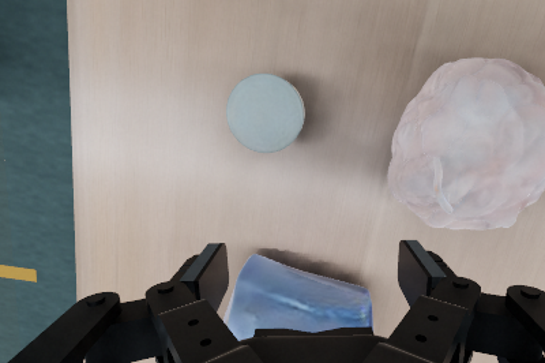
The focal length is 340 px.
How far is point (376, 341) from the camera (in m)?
0.083
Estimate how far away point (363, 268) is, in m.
0.315
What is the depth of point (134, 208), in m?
0.302
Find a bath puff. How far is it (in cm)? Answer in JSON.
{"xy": [469, 112], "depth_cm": 20.8}
